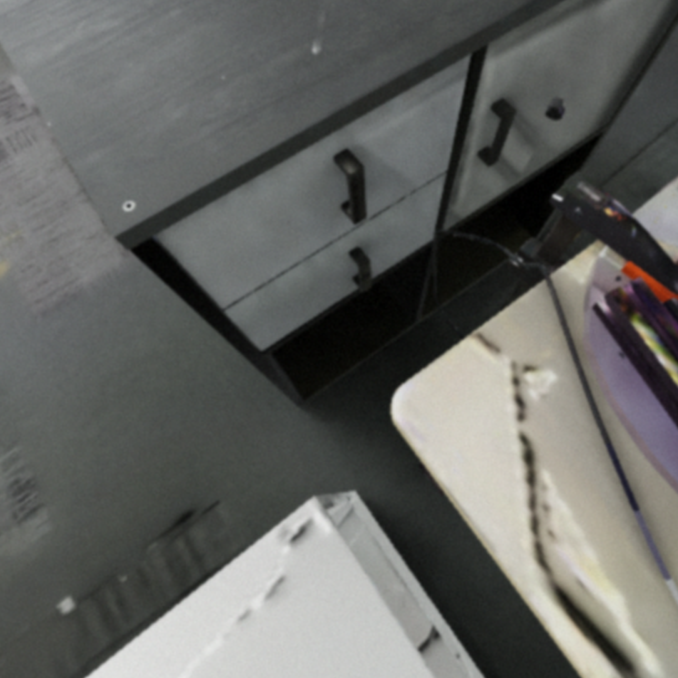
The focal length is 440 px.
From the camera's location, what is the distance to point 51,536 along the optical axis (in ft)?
3.292

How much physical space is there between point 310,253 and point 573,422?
1.085 ft

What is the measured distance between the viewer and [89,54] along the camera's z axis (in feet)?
1.255

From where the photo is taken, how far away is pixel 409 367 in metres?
1.047

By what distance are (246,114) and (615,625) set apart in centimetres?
42.0

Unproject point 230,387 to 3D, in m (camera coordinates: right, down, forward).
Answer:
(-0.256, 0.114, 1.071)

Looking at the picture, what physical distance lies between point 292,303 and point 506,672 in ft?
2.698

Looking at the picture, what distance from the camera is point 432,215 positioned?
0.610m

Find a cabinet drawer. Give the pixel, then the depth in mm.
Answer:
[399,151], 440 mm

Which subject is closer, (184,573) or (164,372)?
(184,573)

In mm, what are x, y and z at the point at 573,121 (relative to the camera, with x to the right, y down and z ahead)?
(357, -331, 633)

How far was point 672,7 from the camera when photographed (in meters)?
0.522

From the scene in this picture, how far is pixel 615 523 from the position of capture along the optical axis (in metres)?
0.257

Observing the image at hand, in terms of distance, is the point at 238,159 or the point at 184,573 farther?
the point at 184,573

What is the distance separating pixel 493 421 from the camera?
0.282 meters

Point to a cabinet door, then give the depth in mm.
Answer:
(591, 44), 483 mm

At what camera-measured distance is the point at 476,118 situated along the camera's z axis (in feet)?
1.540

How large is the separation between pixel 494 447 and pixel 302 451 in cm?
77.6

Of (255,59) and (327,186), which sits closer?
(255,59)
